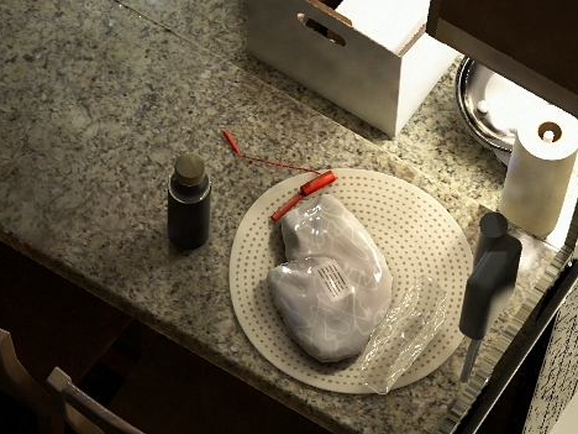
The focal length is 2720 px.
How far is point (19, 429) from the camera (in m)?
5.538
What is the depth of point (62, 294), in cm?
490.6
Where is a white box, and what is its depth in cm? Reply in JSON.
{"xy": [390, 80], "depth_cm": 470.0}
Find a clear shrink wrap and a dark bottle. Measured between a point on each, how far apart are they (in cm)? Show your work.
Clear shrink wrap: pixel (429, 318), depth ≈ 442.0 cm
Dark bottle: pixel (184, 204), depth ≈ 444.0 cm
Offset across the image ≈ 43.9 cm
Depth offset = 444.0 - 442.0 = 2.0 cm
Total distance = √(offset across the image² + depth offset²) = √(43.9² + 2.0²) = 43.9 cm
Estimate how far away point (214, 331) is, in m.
4.518
